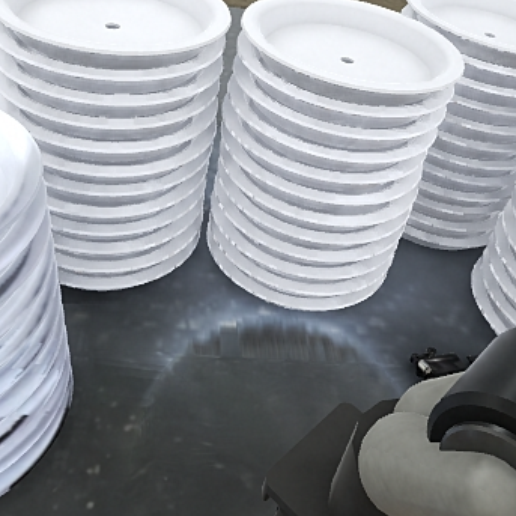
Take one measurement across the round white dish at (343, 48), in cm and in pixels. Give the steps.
Physical size ≈ 17.0 cm
Opposite edges: (240, 23), (460, 78)
Apparent size = sqrt((460 - 240)^2 + (78 - 23)^2) = 227 px
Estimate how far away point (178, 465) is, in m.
0.448
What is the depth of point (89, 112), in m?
0.464
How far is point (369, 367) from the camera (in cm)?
54.9
